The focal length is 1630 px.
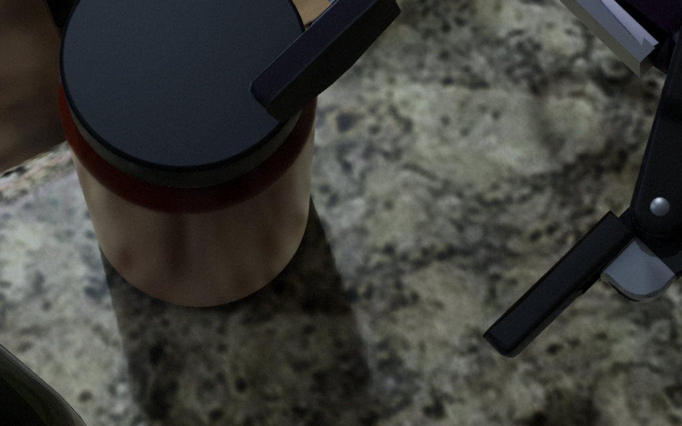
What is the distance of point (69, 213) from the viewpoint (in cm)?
54.3

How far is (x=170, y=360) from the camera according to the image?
1.733 ft

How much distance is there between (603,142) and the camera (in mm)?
560

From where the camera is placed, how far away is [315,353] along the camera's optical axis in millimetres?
531

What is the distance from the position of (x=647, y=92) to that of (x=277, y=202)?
0.544 ft

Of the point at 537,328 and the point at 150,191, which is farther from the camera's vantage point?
the point at 150,191

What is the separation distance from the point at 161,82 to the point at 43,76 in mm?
1093

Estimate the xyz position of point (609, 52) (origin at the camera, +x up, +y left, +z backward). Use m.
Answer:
(0.056, -0.094, -0.571)

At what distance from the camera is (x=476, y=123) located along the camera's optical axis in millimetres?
560

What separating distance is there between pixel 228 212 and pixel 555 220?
14.5cm

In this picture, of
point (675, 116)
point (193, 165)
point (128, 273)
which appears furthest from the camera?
point (128, 273)

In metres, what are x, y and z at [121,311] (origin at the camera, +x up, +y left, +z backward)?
(-0.032, 0.072, -0.533)

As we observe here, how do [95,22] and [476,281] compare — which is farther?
[476,281]

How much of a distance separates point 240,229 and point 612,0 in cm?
15.5

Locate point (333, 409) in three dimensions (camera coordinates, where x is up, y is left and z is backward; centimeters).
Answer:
(-6.3, 0.2, -52.5)

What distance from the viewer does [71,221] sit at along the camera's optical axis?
0.542 meters

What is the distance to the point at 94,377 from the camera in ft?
1.723

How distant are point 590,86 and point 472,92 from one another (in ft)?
0.136

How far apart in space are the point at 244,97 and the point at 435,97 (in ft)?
0.484

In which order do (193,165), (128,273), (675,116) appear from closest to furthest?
(675,116), (193,165), (128,273)

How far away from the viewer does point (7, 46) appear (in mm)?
1501

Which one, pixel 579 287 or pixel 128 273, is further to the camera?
pixel 128 273

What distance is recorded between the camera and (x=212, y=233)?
1.513 feet
